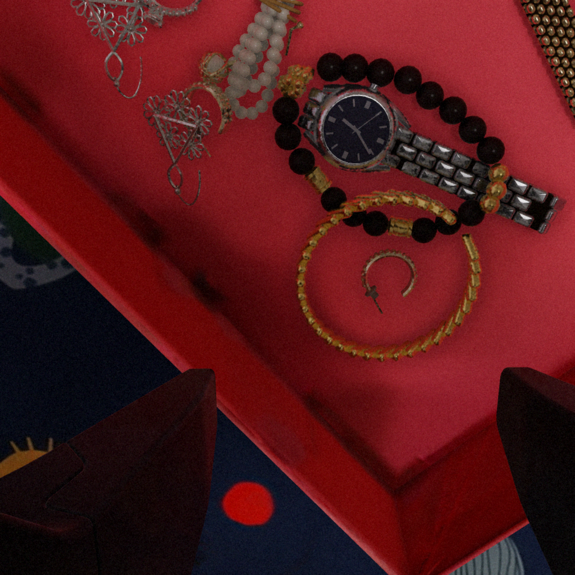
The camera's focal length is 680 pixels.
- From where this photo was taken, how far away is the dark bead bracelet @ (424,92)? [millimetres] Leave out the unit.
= 197
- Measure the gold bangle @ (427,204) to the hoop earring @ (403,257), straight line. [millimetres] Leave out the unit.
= 23
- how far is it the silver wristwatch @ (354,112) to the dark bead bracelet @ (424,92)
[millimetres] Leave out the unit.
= 21
